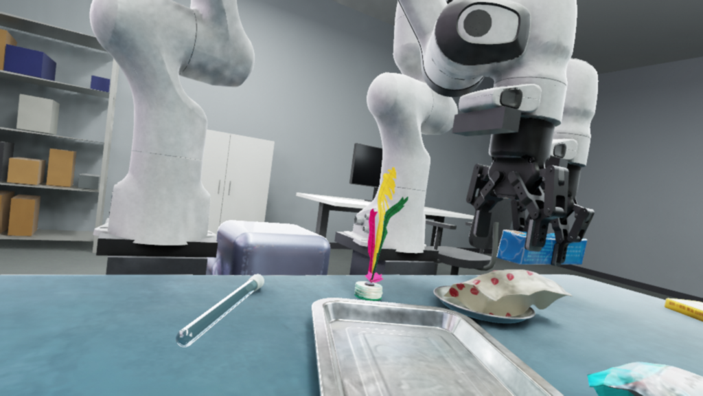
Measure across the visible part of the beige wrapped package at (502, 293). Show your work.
Actual size ≈ 15.6 cm
Endpoints: (445, 296), (564, 290)
Size in the image = √((564 - 445)² + (296 - 290)²) = 119 px
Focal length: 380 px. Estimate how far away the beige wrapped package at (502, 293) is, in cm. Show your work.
Distance = focal length · actual size / size in the image = 380 · 15.6 / 119 = 49.8 cm
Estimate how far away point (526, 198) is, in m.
0.465
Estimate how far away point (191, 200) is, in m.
0.632
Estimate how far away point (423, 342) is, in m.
0.390
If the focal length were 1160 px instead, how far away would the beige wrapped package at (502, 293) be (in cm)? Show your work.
Distance = focal length · actual size / size in the image = 1160 · 15.6 / 119 = 152.1 cm
